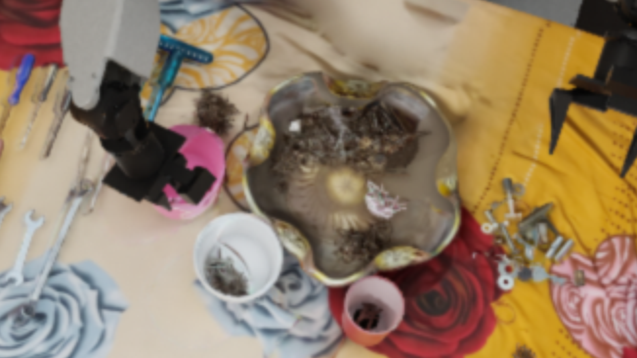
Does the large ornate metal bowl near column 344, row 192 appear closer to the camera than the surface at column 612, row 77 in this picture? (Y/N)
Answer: N
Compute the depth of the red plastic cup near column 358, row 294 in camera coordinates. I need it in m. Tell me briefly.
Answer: Roughly 1.78 m.
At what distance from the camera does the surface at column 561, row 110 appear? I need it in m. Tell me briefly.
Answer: 1.69 m.
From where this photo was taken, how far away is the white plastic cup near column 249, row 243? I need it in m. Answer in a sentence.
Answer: It's roughly 1.83 m from the lens.
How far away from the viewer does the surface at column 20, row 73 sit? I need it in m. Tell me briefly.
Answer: Roughly 1.85 m from the viewpoint.
